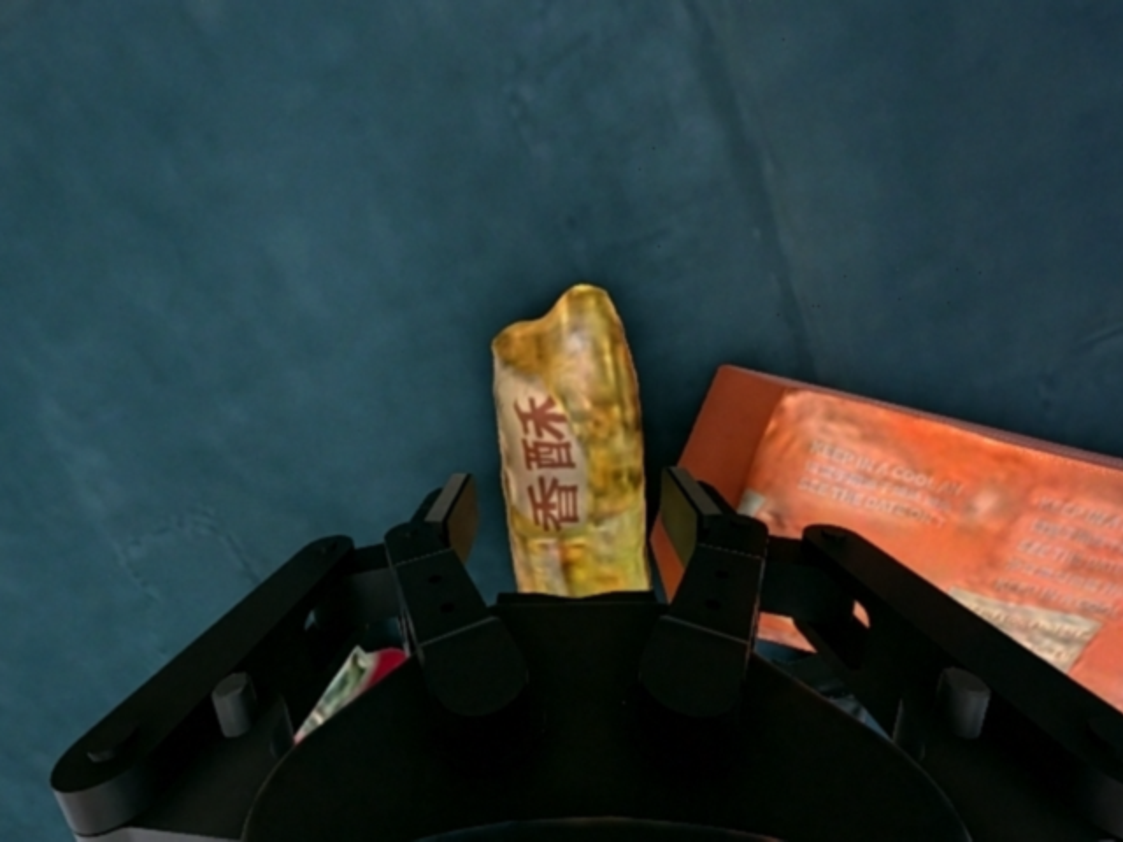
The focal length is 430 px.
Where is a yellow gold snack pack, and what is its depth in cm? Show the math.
Position in the image: (576, 469)
Opposite edges: (500, 449), (642, 435)
Apparent size = sqrt((642 - 500)^2 + (449 - 435)^2) = 143 px
Real size ≈ 5.2 cm
Distance from the camera = focal length * real size / apparent size = 430 * 5.2 / 143 = 15.6 cm
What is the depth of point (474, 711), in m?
0.051
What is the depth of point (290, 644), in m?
0.082
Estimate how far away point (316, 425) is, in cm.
19.1
